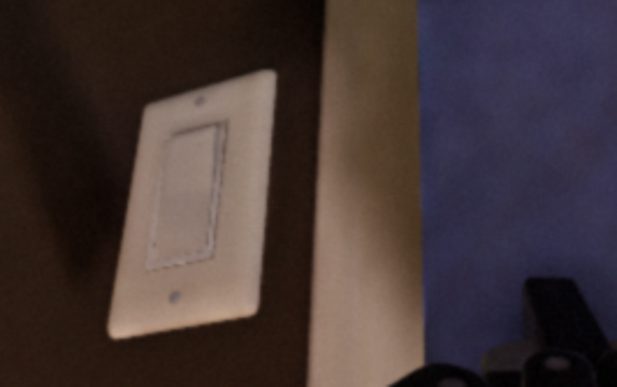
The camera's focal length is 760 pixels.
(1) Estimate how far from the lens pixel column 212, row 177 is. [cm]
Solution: 34.3cm
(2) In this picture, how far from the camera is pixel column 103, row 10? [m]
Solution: 0.455m
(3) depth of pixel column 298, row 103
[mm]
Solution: 346mm
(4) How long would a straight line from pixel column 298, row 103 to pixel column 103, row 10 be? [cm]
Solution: 16.5cm
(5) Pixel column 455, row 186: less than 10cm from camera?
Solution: No
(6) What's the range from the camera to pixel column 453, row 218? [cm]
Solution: 19.4cm
